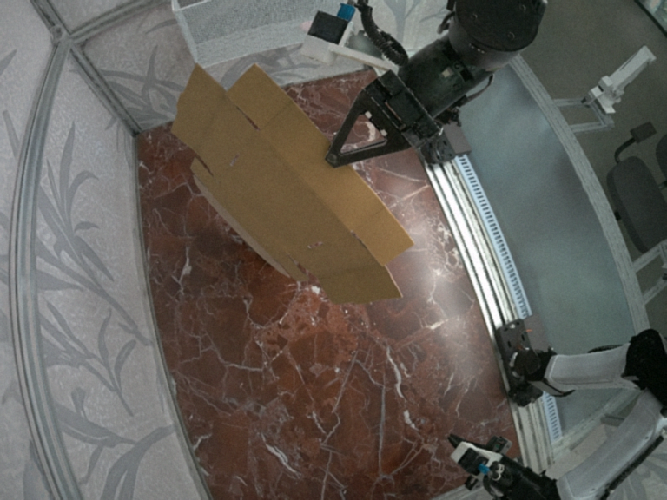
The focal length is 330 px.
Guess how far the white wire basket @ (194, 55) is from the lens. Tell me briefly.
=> Around 56.0 centimeters.
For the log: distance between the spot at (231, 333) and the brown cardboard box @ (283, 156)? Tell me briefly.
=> Just about 46.1 centimeters.
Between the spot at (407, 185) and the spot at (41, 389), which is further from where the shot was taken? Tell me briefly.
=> The spot at (407, 185) is deeper.
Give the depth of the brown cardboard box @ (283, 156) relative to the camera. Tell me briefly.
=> About 31.8 centimeters.
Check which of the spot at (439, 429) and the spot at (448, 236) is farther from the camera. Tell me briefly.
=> Probably the spot at (448, 236).
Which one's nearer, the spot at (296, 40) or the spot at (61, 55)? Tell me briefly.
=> Going with the spot at (61, 55).
